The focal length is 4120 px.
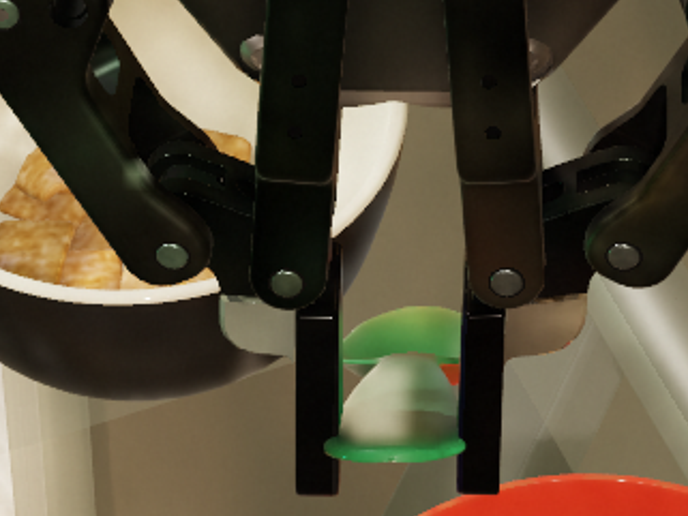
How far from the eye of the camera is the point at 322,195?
62.5 centimetres

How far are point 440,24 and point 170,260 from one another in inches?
2.27

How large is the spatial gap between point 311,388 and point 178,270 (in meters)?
0.031

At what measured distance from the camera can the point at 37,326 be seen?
843 millimetres

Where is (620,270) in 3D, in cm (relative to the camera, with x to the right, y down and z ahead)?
(4.2, 0.2, 63.0)

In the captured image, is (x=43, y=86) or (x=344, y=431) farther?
(x=344, y=431)

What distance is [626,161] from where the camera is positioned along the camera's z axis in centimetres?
64.0

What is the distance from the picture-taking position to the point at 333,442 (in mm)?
650

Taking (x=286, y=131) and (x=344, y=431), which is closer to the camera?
(x=286, y=131)

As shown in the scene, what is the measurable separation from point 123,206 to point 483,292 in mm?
57

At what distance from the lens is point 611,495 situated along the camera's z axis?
0.823 metres

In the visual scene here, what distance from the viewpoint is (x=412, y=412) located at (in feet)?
2.188

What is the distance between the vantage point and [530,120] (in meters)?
0.612

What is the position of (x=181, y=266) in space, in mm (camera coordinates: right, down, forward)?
(-25, 1, 632)

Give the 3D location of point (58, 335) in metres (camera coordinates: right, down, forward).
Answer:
(-0.058, 0.016, 0.844)

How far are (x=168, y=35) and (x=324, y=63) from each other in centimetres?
31.8

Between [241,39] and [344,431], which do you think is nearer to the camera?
[241,39]

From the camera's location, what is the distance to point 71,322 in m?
0.838

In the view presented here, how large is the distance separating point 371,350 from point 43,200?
14.8 centimetres

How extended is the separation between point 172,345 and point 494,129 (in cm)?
24.2

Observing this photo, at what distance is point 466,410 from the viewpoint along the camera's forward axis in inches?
25.54
